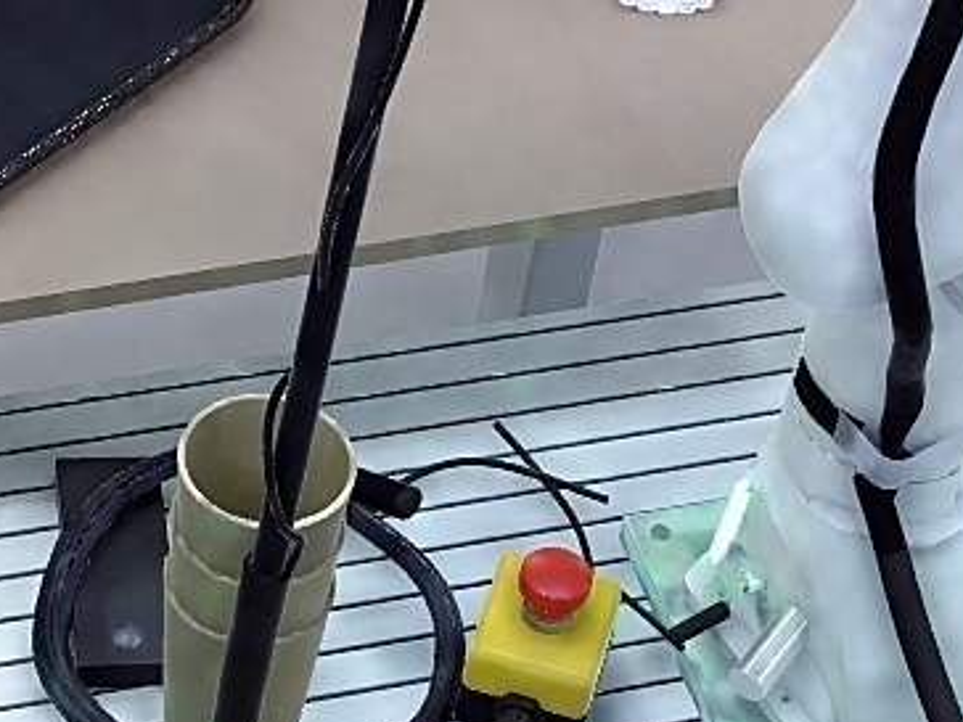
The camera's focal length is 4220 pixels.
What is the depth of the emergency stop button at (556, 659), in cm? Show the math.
True size ≈ 7.2 cm
Opposite edges: (474, 634), (601, 674)
Size in pixels = sqrt((601 - 474)^2 + (674 - 634)^2) = 133 px
Depth = focal length * true size / size in pixels = 4220 * 7.2 / 133 = 228.5 cm
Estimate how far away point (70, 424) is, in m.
2.424
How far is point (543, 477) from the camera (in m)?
2.426
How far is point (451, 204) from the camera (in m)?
2.350
